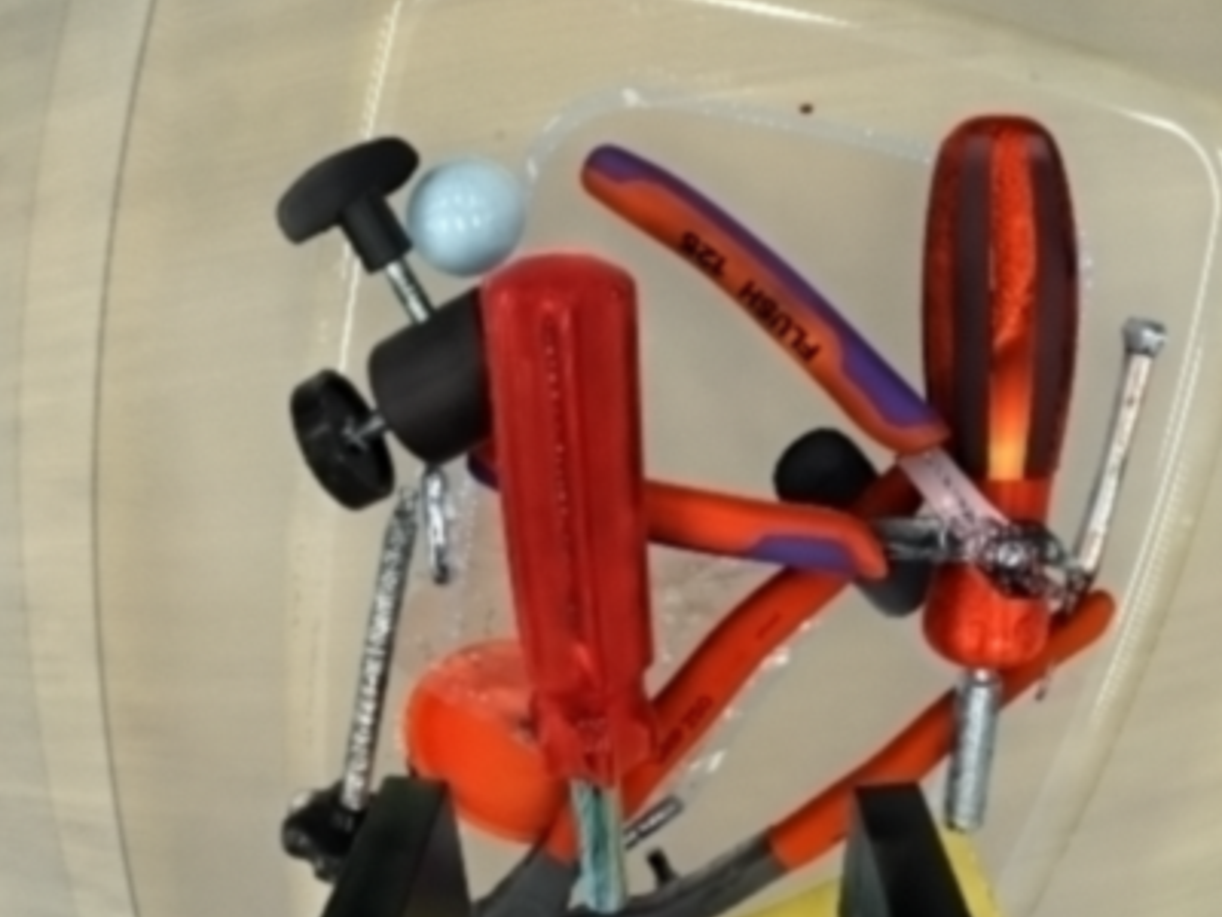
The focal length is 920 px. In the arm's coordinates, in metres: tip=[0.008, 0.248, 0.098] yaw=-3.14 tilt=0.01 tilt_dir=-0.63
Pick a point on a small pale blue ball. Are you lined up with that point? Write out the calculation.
Small pale blue ball: at (450, 215)
Spot straight below the gripper: (667, 546)
Gap right in the picture ≈ -0.041 m
Gap up in the picture ≈ 0.066 m
Picture right, in the arm's axes = (cos(yaw), sin(yaw)) = (cos(-3.14), sin(-3.14)) = (-1.000, -0.002)
Picture up, in the arm's axes = (-sin(yaw), cos(yaw)) = (0.002, -1.000)
Move = gap right · picture right + gap up · picture up = -0.041 · (-1.000, -0.002) + 0.066 · (0.002, -1.000) = (0.041, -0.066) m
New position = tip + move = (0.008, 0.248) + (0.041, -0.066) = (0.049, 0.182) m
Distance to move = √(0.041² + (-0.066)²) = 0.078 m
Lined up (within 0.02 m)? 0.078 ≥ 0.02, so no
